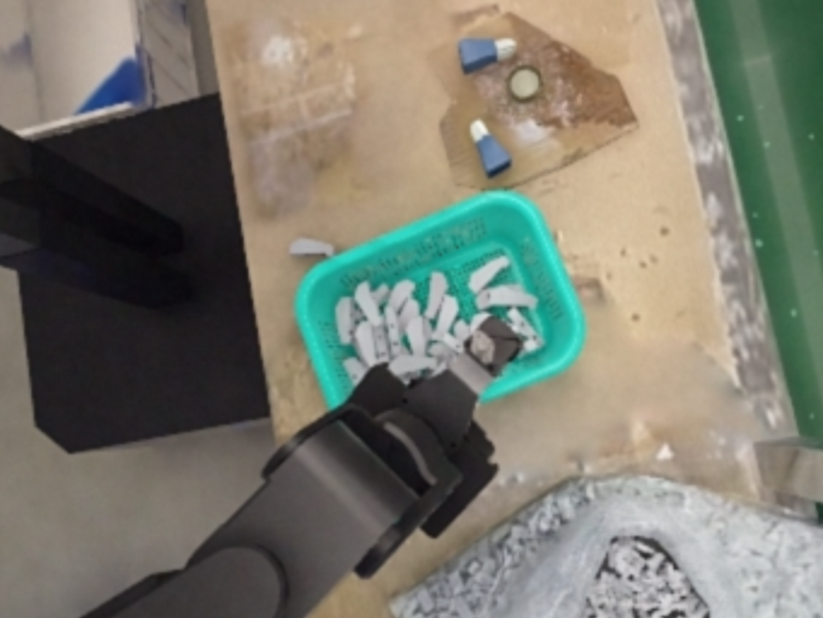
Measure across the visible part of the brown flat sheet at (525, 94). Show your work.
True size ≈ 14.8 cm
Edges: (441, 136), (593, 61)
Size in the image = √((593 - 441)² + (136 - 61)²) = 169 px
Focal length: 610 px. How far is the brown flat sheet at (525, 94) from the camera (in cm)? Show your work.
Depth = focal length × true size / size in the image = 610 × 14.8 / 169 = 53.4 cm
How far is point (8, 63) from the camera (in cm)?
137.6
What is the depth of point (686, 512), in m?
0.482
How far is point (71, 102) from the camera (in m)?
1.434
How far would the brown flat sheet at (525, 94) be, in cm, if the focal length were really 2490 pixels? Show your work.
Depth = focal length × true size / size in the image = 2490 × 14.8 / 169 = 218.1 cm
